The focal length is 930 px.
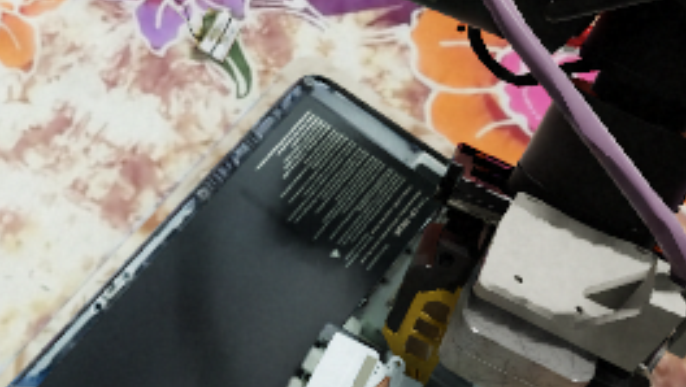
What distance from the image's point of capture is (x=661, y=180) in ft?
1.15

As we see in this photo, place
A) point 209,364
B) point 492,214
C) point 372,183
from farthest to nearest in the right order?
point 372,183
point 209,364
point 492,214

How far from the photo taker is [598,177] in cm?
35.2

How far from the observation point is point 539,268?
315 mm

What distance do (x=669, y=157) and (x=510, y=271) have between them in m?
0.08

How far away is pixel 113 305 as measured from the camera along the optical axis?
0.42 metres

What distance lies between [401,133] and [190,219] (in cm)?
11.7

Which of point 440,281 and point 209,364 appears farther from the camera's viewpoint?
point 209,364

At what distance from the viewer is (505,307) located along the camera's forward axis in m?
0.30

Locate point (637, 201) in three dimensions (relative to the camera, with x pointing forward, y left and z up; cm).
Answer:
(26.3, -7.5, -0.2)

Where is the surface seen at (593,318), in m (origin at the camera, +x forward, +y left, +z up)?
(0.300, -0.073, -0.037)

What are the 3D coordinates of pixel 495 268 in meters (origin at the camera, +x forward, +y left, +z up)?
(0.309, -0.046, -0.024)

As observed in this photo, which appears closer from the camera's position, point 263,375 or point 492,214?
point 492,214

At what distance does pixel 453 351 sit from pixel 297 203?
0.530ft

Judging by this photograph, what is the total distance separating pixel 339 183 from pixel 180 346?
11.2 centimetres

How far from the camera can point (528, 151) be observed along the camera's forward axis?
14.75 inches

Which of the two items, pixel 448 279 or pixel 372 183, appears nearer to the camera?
pixel 448 279

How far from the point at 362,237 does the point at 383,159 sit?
0.142 feet

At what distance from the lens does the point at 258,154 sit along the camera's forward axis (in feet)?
1.51

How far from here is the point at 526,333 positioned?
1.000 feet

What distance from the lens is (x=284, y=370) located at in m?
0.42

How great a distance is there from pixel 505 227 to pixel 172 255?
0.17 metres

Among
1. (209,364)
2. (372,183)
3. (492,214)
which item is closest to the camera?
(492,214)
